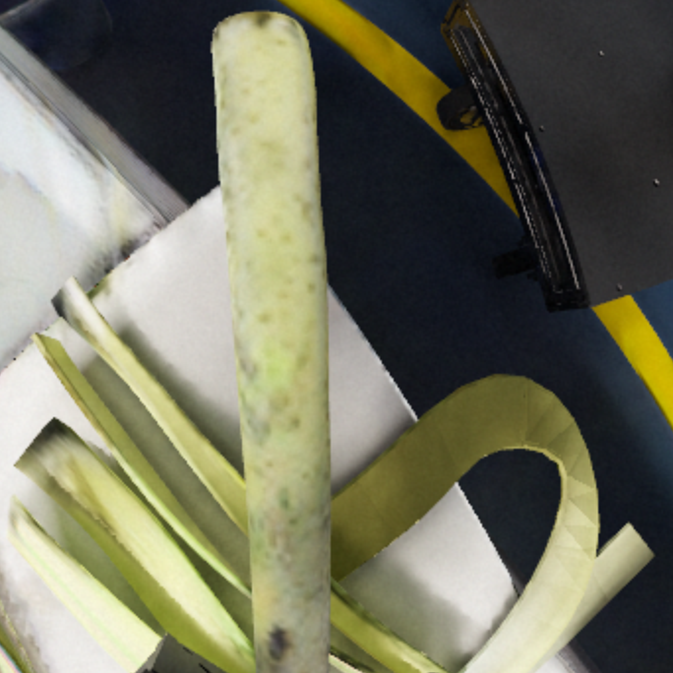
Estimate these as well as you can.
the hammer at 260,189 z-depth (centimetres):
12
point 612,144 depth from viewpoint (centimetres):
70
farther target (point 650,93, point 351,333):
point 650,93
